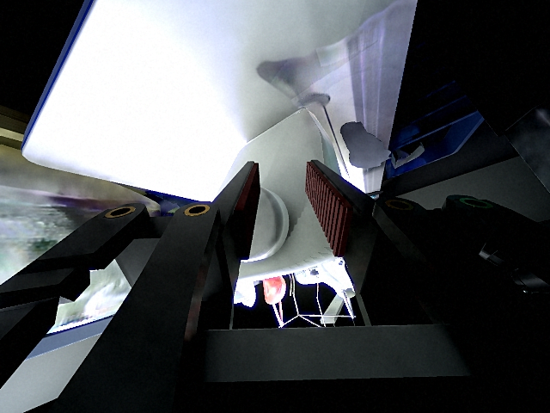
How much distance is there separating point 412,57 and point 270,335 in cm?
143.0

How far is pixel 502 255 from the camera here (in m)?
0.74

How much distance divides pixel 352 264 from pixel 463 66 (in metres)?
0.89

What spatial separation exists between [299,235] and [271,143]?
158 mm

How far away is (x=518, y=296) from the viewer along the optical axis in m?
0.02

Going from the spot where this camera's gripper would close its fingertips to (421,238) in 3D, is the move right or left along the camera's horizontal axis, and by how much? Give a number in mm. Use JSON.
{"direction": "right", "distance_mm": 22}

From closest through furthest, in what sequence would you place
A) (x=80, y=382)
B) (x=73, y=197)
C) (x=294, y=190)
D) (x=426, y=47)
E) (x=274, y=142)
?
(x=80, y=382) → (x=294, y=190) → (x=274, y=142) → (x=73, y=197) → (x=426, y=47)

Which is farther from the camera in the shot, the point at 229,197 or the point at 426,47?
the point at 426,47

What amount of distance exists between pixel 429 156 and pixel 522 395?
5.546ft

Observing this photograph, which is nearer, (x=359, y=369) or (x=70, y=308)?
(x=359, y=369)

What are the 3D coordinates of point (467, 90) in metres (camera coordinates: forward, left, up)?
(0.573, -0.637, 0.383)

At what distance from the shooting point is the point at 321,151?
19.6 centimetres

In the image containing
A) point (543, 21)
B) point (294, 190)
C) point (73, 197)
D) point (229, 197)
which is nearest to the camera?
point (229, 197)

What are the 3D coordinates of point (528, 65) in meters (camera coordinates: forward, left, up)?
(0.424, -0.621, 0.345)

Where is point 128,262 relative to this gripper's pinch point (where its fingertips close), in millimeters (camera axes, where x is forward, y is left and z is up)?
(-76, 43, -34)

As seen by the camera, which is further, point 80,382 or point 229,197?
point 229,197

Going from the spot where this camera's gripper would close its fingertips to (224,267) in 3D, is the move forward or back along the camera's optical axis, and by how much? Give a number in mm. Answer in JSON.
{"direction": "back", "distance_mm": 74}

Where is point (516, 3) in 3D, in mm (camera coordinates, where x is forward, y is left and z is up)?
(453, -631, 532)

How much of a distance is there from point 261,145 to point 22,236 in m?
0.36

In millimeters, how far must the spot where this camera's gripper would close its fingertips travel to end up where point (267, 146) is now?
154

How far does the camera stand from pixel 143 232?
0.04 metres

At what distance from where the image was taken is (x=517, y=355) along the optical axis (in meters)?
0.02

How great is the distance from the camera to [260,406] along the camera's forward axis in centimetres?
1.7

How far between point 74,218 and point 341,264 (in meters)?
1.32

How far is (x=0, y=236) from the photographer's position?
0.764ft

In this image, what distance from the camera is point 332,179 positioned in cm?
7.9

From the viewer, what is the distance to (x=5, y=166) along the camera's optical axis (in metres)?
0.27
